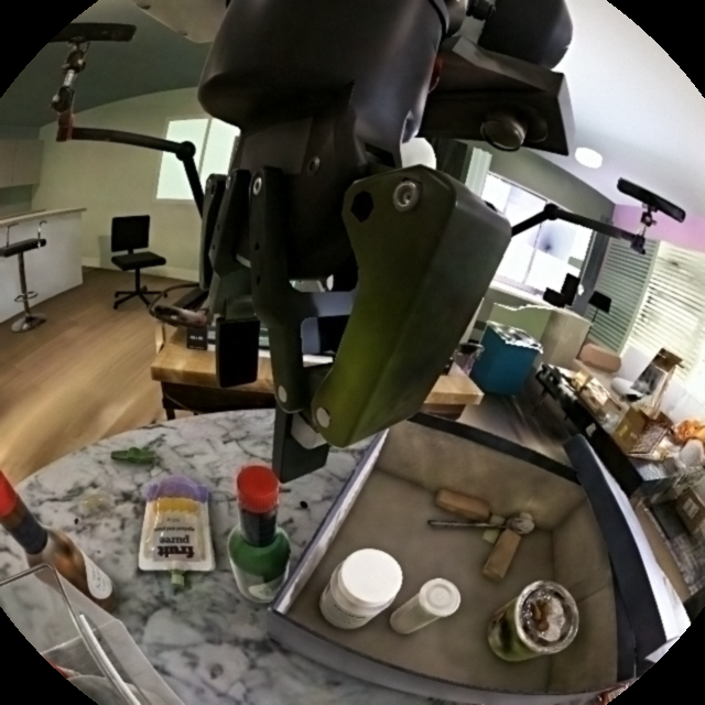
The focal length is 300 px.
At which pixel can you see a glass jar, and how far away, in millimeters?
(516, 635), 154 millimeters

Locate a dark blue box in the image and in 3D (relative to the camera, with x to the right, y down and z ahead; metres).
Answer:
[620, 542], at (0.273, 0.193, 0.171)

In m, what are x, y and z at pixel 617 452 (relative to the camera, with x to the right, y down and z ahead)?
(1.466, 0.552, 1.131)

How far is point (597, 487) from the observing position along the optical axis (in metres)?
0.243

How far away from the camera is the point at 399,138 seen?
61mm

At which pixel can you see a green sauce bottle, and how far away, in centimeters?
[266,576], 16.7 centimeters

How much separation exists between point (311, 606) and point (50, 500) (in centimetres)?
32.7

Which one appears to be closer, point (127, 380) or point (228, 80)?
point (228, 80)

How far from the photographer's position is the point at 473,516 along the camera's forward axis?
33.6cm

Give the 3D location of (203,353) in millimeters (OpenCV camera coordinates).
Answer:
(-258, 1, 473)

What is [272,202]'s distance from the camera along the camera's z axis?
6.7 centimetres

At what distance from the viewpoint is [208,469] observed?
1.087 feet

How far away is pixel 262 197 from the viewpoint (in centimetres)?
6.7

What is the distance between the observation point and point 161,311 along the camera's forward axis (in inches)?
17.47

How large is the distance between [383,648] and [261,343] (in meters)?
0.466

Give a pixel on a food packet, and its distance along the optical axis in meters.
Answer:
(179, 533), 0.224 meters

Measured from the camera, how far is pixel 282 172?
0.223ft

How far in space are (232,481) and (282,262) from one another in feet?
1.118

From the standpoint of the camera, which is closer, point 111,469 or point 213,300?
point 213,300

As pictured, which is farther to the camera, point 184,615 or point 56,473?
point 56,473

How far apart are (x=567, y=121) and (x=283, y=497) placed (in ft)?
1.346
